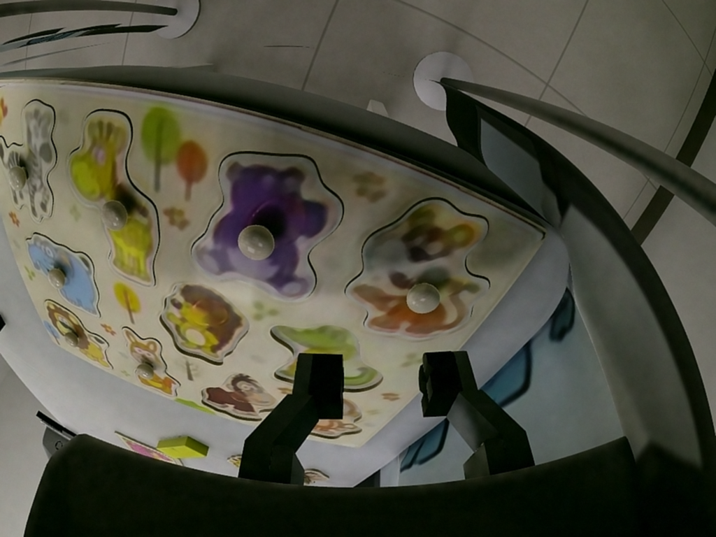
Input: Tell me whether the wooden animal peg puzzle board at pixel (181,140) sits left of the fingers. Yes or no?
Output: Yes.
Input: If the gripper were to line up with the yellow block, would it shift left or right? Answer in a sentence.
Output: The answer is left.
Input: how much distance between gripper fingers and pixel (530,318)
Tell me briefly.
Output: About 9.1 cm from pixel (530,318).
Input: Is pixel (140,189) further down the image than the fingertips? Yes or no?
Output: No.
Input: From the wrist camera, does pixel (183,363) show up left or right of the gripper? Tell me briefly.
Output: Hmm, left.
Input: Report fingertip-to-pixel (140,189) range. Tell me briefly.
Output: Around 11.4 cm, I'd say.
